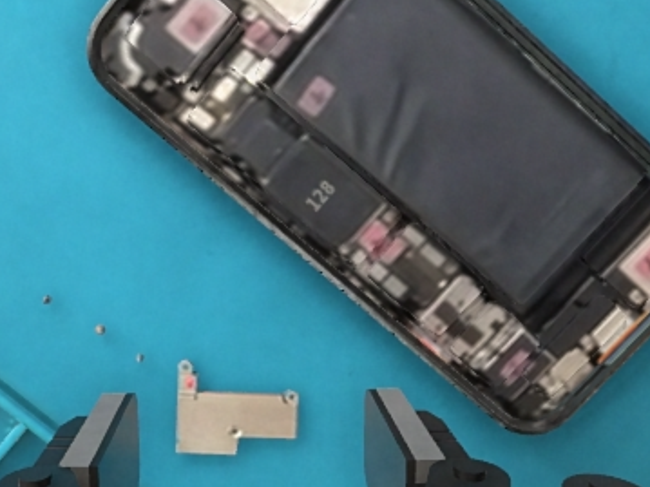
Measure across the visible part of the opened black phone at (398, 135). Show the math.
Real size: about 7.3 cm
Edges: (293, 249), (512, 14)
Size in pixels = sqrt((512 - 293)^2 + (249 - 14)^2) = 321 px
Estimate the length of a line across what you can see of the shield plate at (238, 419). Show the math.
Real size: about 3.1 cm
Edges: (177, 406), (298, 409)
Size in pixels = sqrt((298 - 177)^2 + (409 - 406)^2) = 121 px
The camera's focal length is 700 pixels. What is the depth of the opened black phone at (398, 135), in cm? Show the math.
Depth = focal length * real size / size in pixels = 700 * 7.3 / 321 = 15.9 cm
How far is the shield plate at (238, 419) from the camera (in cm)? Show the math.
Depth = focal length * real size / size in pixels = 700 * 3.1 / 121 = 17.9 cm
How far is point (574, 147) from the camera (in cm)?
16.3
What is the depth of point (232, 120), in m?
0.163
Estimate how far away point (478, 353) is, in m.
0.172
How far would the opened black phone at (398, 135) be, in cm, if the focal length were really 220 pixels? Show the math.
Depth = focal length * real size / size in pixels = 220 * 7.3 / 321 = 5.0 cm
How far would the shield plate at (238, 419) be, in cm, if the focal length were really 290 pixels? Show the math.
Depth = focal length * real size / size in pixels = 290 * 3.1 / 121 = 7.4 cm
